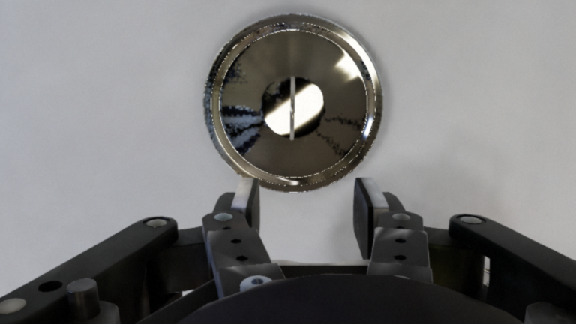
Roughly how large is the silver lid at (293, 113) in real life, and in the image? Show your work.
True size ~ 10.0 cm
Endpoints: (293, 12), (293, 193)
Size in pixels = 193 - 12 = 181 px
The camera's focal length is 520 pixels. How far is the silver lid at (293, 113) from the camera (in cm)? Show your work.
Distance from the camera = focal length * true size / size in pixels = 520 * 10.0 / 181 = 28.7 cm
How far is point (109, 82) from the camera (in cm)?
29.1
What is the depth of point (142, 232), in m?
0.137
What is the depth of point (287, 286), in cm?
5.9
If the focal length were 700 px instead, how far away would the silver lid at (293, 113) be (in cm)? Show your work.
Distance from the camera = focal length * true size / size in pixels = 700 * 10.0 / 181 = 38.7 cm
